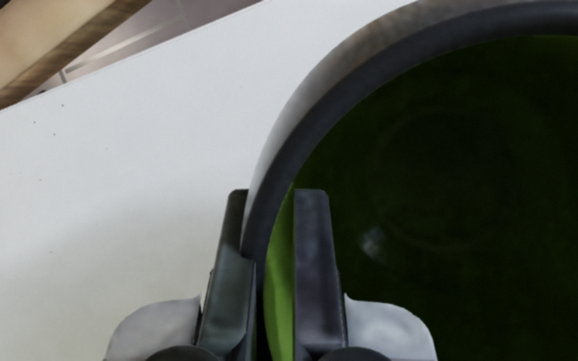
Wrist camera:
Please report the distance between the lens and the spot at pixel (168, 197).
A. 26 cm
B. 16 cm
A.
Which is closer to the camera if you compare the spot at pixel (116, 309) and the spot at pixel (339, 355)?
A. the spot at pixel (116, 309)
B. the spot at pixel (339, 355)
B.
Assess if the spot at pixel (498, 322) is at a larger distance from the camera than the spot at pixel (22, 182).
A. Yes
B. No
B.
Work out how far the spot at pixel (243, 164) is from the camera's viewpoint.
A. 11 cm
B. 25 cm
B.
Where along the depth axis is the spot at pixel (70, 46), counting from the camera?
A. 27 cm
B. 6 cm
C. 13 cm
A.
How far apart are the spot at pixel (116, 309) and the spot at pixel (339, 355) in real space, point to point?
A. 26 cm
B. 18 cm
A.
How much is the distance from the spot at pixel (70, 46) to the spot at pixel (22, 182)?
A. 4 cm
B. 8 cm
B.
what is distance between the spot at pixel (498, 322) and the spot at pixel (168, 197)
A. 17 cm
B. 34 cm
A.
